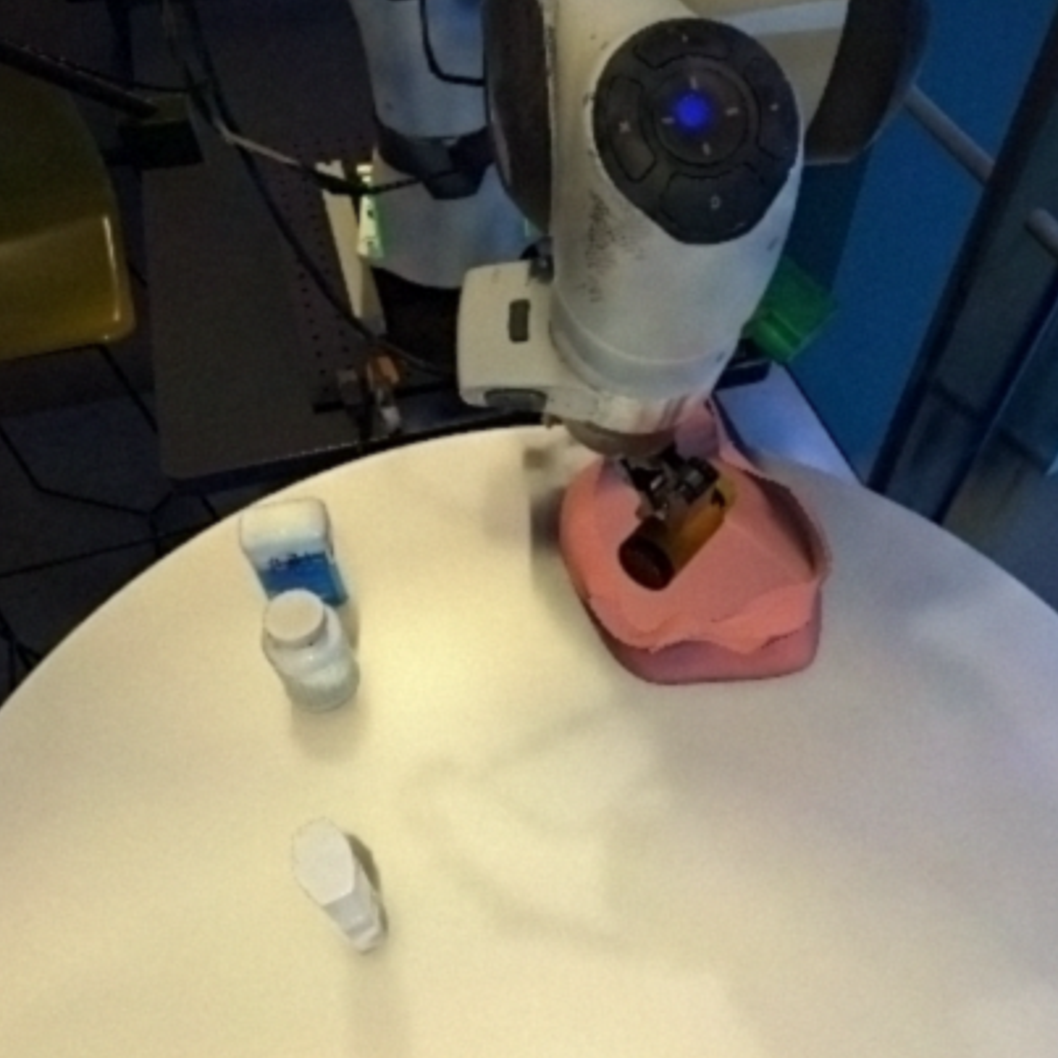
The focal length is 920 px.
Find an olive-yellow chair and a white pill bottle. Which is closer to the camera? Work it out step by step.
Olive-yellow chair: pixel (27, 242), depth ≈ 156.6 cm
White pill bottle: pixel (332, 681), depth ≈ 63.4 cm
Depths: 63.4 < 156.6
Closer: white pill bottle
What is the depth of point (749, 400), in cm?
240.9
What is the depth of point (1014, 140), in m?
1.27
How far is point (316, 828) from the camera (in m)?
0.50
